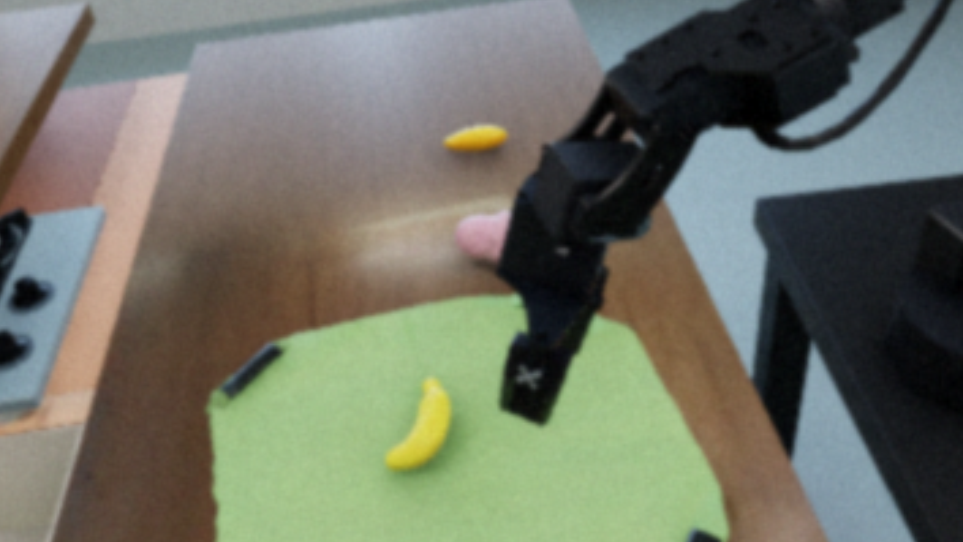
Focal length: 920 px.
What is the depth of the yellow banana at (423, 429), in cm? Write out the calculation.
Actual span ≈ 5.8 cm
Edges: (402, 471), (443, 392)
Span in pixels = sqrt((443 - 402)^2 + (471 - 392)^2) = 89 px
Depth = focal length * actual span / span in pixels = 920 * 5.8 / 89 = 60.0 cm
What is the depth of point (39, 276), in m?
0.808
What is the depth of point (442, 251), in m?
0.761
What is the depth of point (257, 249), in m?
0.787
